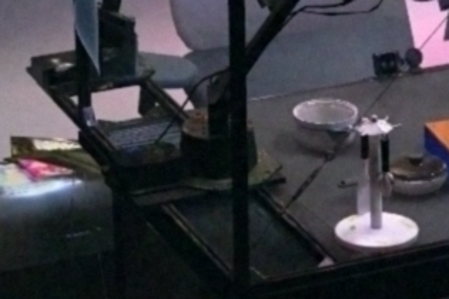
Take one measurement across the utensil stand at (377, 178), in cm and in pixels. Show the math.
Real size ≈ 22.0 cm
Opposite edges: (377, 117), (377, 251)
Apparent size = 251 − 117 = 134 px
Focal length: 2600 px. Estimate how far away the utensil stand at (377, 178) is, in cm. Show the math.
Distance from the camera = focal length × real size ÷ apparent size = 2600 × 22.0 ÷ 134 = 426.9 cm
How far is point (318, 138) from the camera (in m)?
4.63
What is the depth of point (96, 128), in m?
4.69
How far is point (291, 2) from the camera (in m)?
4.39
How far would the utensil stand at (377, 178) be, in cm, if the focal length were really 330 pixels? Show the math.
Distance from the camera = focal length × real size ÷ apparent size = 330 × 22.0 ÷ 134 = 54.2 cm
